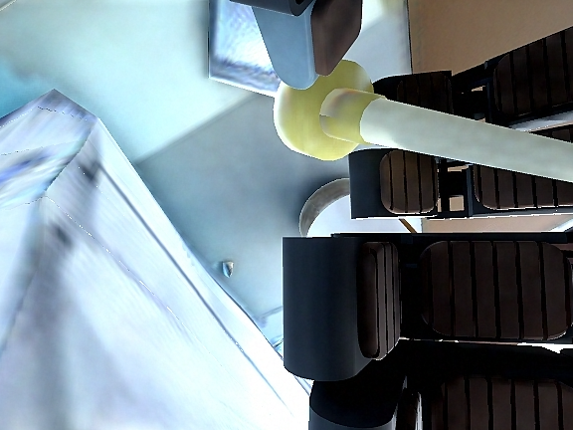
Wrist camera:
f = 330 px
Q1. Find the real distance, not the image one, between pixel (216, 314) and pixel (108, 213). Measure in meters.
A1. roughly 0.098 meters

Q2. Find the real distance, not the image one, between pixel (302, 80) and pixel (477, 70). Measure in meters.
A2. roughly 0.059 meters

Q3. Find the real distance, not the image one, between pixel (409, 29) and pixel (320, 114). Measure in meters.
A3. roughly 0.137 meters

Q4. I'd like to know how much farther pixel (216, 314) is than pixel (477, 70) from where the camera is. Measure in meters.
A4. roughly 0.078 meters

Q5. closer one? pixel (409, 29) / pixel (302, 80)
A5. pixel (302, 80)

Q6. which one is more distant pixel (320, 114) or pixel (438, 342)
A6. pixel (320, 114)

Q7. How far off is pixel (108, 213) from whoever took this picture, in meters?
A7. roughly 0.106 meters

